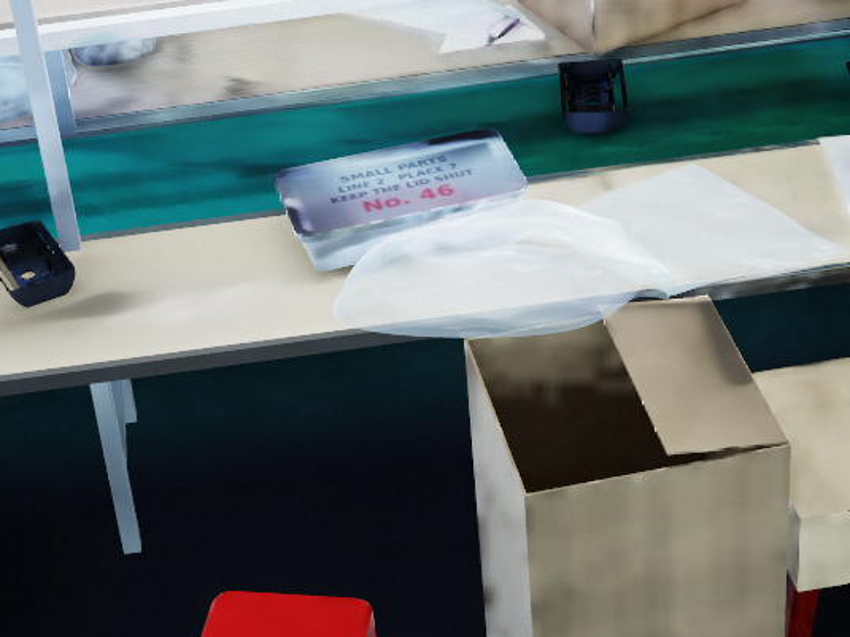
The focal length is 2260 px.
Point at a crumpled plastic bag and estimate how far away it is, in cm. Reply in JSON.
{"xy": [507, 291], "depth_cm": 377.7}
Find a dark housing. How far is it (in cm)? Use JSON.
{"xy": [27, 256], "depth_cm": 413.6}
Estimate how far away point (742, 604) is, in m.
3.73
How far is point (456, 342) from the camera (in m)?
5.07
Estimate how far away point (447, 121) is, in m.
4.41
